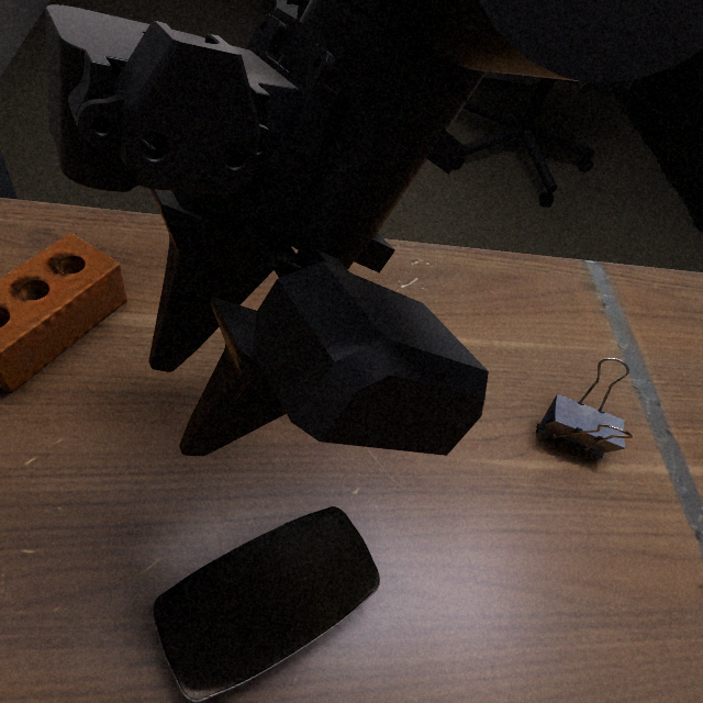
Is the binder clip at (583,419) nearer to the point the photo was taken from than the black whiteboard eraser at (283,568)? (Y/N) Answer: N.
Is the point at (404,231) further away from the camera than the orange brown block at (56,296)? (Y/N) Answer: Y.
the depth at the point at (21,230) in centimeters? Tell me briefly. Answer: I'd estimate 42 cm.
